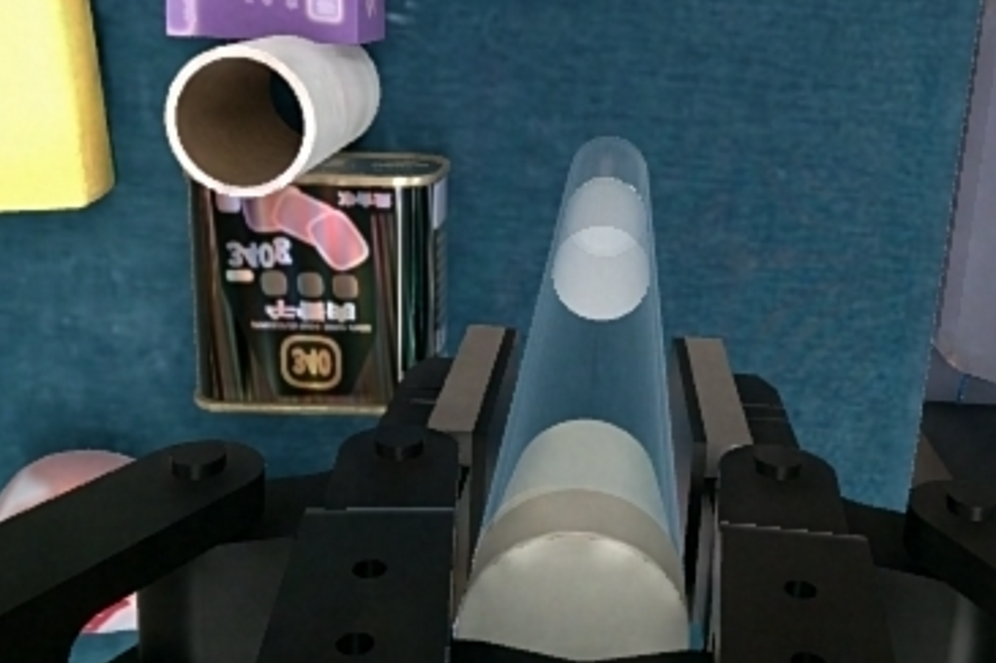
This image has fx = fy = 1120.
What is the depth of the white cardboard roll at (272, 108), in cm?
37.8
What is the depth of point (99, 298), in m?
0.456
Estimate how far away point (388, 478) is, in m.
0.106
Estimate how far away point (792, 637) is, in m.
0.078
